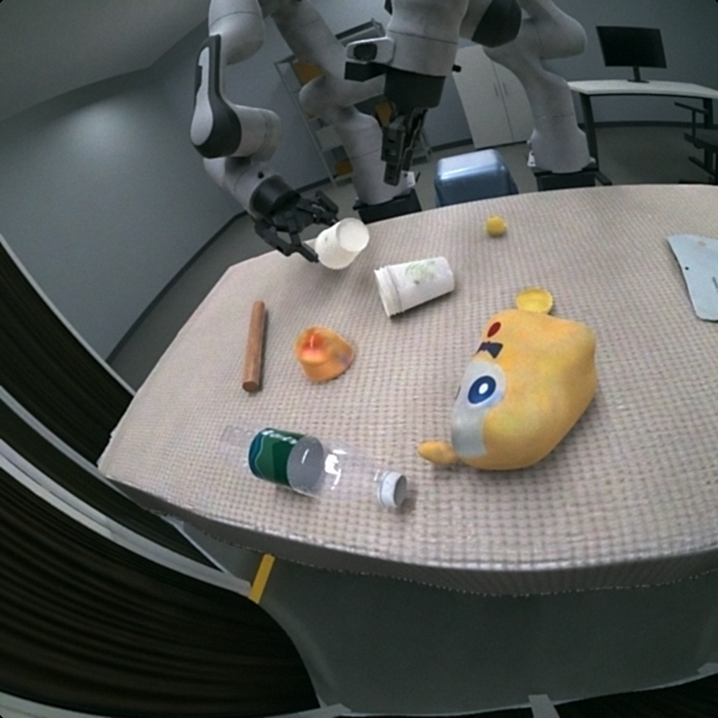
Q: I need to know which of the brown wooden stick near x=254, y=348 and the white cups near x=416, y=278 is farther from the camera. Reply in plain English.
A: My answer is the brown wooden stick.
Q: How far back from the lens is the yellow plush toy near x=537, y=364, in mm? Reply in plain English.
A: Roughly 244 millimeters from the viewpoint.
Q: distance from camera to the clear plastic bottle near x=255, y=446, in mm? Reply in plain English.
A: Approximately 346 millimeters.
